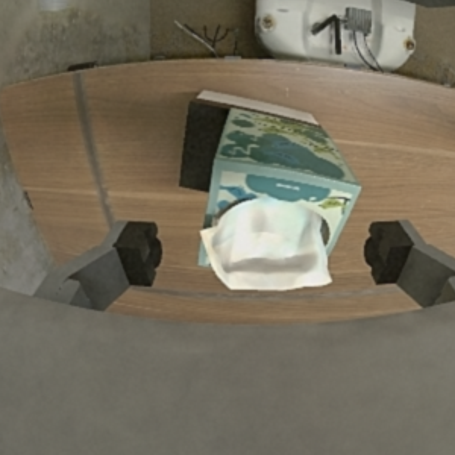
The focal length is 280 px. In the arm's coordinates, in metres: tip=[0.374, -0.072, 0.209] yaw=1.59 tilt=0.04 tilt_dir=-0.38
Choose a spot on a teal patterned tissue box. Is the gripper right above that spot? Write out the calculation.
Teal patterned tissue box: pixel (254, 155)
Going straight down, the gripper lands at: (259, 88)
Error right in the picture ~ -0.005 m
Error up in the picture ~ -0.016 m
Picture right, in the arm's axes = (cos(yaw), sin(yaw)) = (cos(1.59), sin(1.59)) = (-0.019, 1.000)
Picture up, in the arm's axes = (-sin(yaw), cos(yaw)) = (-1.000, -0.019)
Move = error right * picture right + error up * picture up = -0.005 * (-0.019, 1.000) + (-0.016) * (-1.000, -0.019) = (0.016, -0.005) m
Target = tip + move = (0.374, -0.072) + (0.016, -0.005) = (0.390, -0.077) m
Distance to move = sqrt(0.016**2 + (-0.005)**2) = 0.017 m
Lined up (within 0.02 m)? 0.017 < 0.02, so yes
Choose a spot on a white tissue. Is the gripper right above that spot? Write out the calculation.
White tissue: pixel (234, 249)
Going straight down, the gripper lands at: (259, 88)
Error right in the picture ~ -0.018 m
Error up in the picture ~ -0.067 m
Picture right, in the arm's axes = (cos(yaw), sin(yaw)) = (cos(1.59), sin(1.59)) = (-0.019, 1.000)
Picture up, in the arm's axes = (-sin(yaw), cos(yaw)) = (-1.000, -0.019)
Move = error right * picture right + error up * picture up = -0.018 * (-0.019, 1.000) + (-0.067) * (-1.000, -0.019) = (0.067, -0.017) m
Target = tip + move = (0.374, -0.072) + (0.067, -0.017) = (0.441, -0.089) m
Distance to move = sqrt(0.067**2 + (-0.017)**2) = 0.069 m
Lined up (within 0.02 m)? 0.069 >= 0.02, so no
